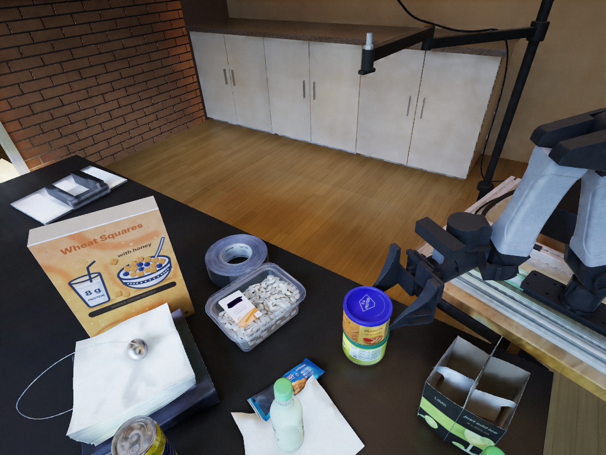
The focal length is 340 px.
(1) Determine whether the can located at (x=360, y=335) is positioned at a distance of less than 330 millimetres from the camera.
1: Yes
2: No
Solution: 2
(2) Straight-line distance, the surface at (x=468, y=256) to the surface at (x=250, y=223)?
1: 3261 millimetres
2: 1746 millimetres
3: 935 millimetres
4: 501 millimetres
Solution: 2
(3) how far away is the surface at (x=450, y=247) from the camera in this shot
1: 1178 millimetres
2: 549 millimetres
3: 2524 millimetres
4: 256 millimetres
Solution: 2
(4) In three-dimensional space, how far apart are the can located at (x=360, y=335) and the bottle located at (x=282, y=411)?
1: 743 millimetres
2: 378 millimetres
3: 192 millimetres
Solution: 3
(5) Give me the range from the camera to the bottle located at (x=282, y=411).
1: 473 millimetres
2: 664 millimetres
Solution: 1
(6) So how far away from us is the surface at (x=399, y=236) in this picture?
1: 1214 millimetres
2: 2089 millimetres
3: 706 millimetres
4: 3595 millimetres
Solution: 2
